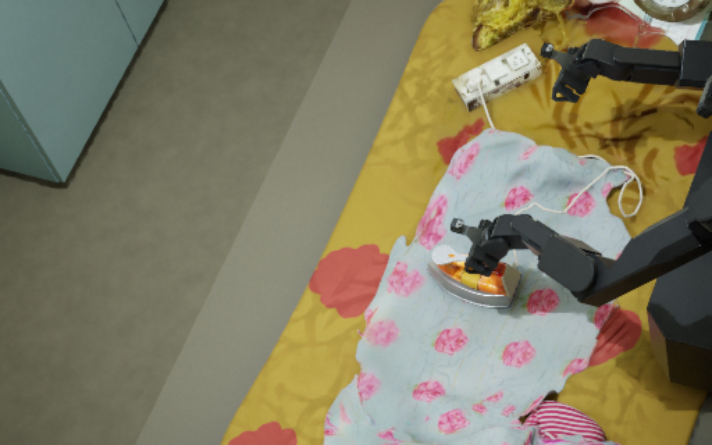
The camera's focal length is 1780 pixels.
Query: Tell me how far into the scene the point at (49, 32) sits, measured from the camera. Give it in meters. Digits only.
Result: 4.4
Query: Tell me if the point at (351, 422) is beyond 3 metres from the camera. Answer yes or no.
Result: Yes.
Query: Find the distance between the point at (380, 264) and the camera. Give it in meters. Digits only.
Result: 4.4
Query: Between the point at (351, 422) and the point at (580, 20), how far is it? Give it in meters. Digits only.
Result: 1.3
Query: Taking depth into account, what's the distance between the white power strip at (509, 66) and the point at (380, 264)? Give it in meters. Digits only.
Result: 0.6
Query: How far is the white power strip at (509, 66) from me, looking through this camera? Give it in meters. Digits only.
Result: 4.6
Query: Can you measure the point at (53, 420) to the point at (49, 32)? Give it in meters. Digits only.
Result: 1.0
Query: Quick check: how far is the point at (369, 287) from the point at (397, 155)? Give it in meters. Digits only.
Result: 0.4
